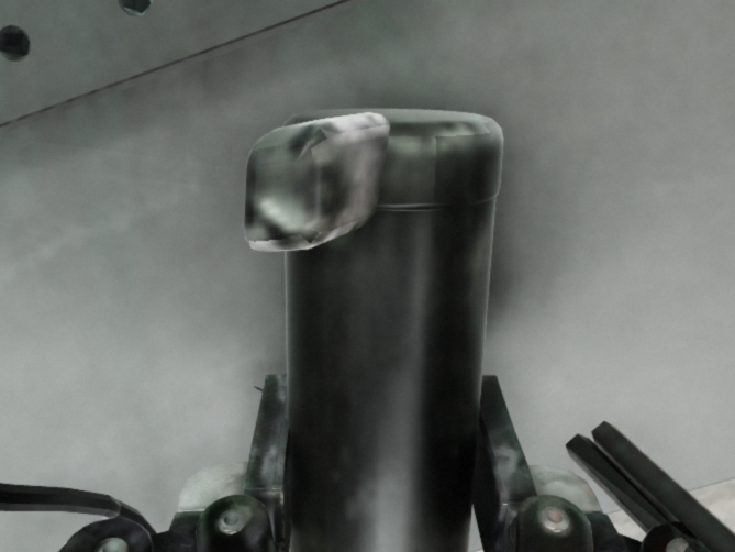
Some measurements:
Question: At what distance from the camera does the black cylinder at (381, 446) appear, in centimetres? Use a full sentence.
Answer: The range from the camera to the black cylinder at (381, 446) is 12.1 centimetres.

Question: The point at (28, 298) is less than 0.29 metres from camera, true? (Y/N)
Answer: Y

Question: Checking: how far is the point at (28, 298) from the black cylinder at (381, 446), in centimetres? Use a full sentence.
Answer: The black cylinder at (381, 446) lies at a distance from the point at (28, 298) of about 9.4 centimetres.

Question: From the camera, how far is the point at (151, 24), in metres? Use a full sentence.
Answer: The distance from the camera to the point at (151, 24) is 0.125 metres.

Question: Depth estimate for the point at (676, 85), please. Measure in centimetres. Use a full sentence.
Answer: The point at (676, 85) lies at roughly 14.8 centimetres from the camera.

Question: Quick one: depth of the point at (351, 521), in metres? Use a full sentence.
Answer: From the lens, the point at (351, 521) is about 0.127 metres away.

